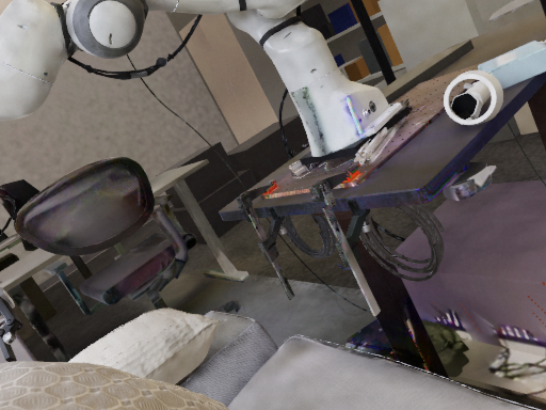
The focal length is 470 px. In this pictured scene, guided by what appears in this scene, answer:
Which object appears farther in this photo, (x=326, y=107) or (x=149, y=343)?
(x=149, y=343)

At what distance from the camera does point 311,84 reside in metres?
0.890

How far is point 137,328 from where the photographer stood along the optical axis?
1.015 metres

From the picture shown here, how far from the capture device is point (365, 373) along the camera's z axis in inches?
34.99

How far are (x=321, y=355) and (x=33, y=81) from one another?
75.3 centimetres

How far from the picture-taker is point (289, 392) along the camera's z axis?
0.918 metres

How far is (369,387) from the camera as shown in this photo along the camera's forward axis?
843mm

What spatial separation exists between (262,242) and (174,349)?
28.4cm

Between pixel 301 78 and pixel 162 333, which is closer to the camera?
pixel 301 78

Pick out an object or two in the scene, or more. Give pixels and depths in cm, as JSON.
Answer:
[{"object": "black clamp", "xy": [270, 254], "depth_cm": 99.9}, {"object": "white vr controller", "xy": [465, 106], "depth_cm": 80.7}]

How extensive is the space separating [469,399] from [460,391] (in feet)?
0.084

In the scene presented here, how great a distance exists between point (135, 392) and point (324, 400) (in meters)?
0.394

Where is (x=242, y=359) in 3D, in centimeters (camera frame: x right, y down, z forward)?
(-6.9, 35.0, 107.5)

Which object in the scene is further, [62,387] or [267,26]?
[267,26]

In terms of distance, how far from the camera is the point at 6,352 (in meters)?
0.672

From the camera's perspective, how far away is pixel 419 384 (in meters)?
0.816

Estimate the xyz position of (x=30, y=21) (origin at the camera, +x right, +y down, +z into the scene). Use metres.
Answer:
(-0.363, -0.274, 0.681)

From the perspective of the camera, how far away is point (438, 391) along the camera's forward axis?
0.791 m
